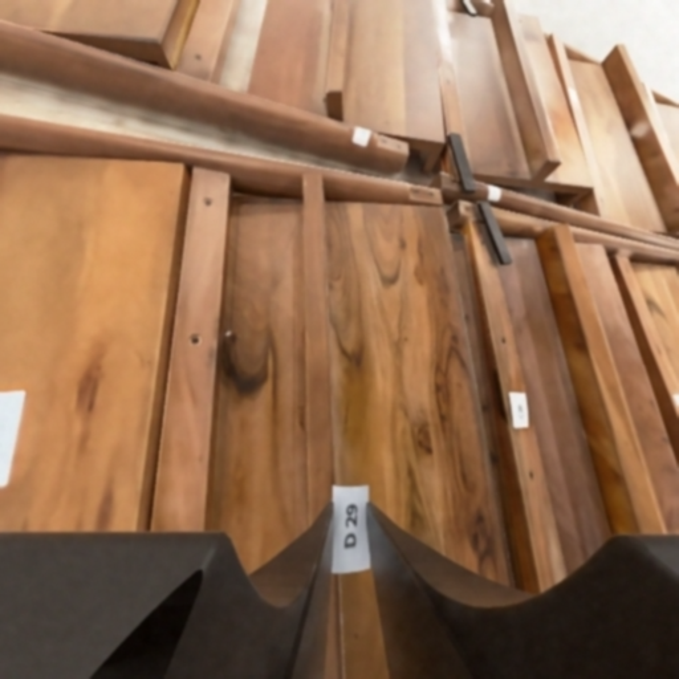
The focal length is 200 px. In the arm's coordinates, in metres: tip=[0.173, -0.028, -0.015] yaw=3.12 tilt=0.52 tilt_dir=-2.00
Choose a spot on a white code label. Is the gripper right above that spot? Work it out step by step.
White code label: pixel (520, 417)
Spot straight below the gripper: (326, 460)
Error right in the image ~ 0.242 m
Error up in the image ~ 0.023 m
Image right, in the arm's axes = (cos(yaw), sin(yaw)) = (cos(3.12), sin(3.12)) = (-1.000, 0.022)
Image up, in the arm's axes = (-sin(yaw), cos(yaw)) = (-0.022, -1.000)
Move = error right * image right + error up * image up = 0.242 * (-1.000, 0.022) + 0.023 * (-0.022, -1.000) = (-0.243, -0.018) m
New position = tip + move = (0.173, -0.028) + (-0.243, -0.018) = (-0.070, -0.046) m
Distance to move = sqrt((-0.243)**2 + (-0.018)**2) = 0.244 m
Lined up (within 0.02 m)? 0.244 >= 0.02, so no
